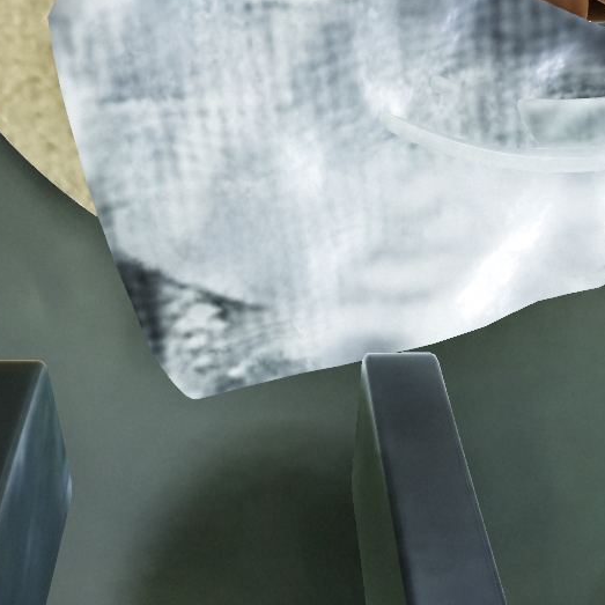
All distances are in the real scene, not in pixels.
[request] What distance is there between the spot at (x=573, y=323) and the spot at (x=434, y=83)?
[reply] Approximately 0.100 m.
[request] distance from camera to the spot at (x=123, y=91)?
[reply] Close to 0.078 m.
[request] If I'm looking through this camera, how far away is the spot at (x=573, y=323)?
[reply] It's 0.173 m away.
